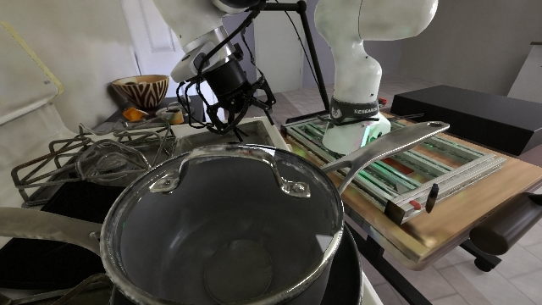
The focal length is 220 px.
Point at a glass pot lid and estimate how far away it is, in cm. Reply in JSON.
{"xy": [171, 236], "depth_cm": 12.9}
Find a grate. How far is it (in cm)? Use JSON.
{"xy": [97, 133], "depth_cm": 45.7}
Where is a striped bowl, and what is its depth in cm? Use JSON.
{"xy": [135, 97], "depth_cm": 123.6}
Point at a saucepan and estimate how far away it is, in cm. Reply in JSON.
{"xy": [376, 150], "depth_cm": 21.8}
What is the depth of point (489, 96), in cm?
97.7
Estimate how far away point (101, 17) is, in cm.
127.6
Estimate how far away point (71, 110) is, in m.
0.935
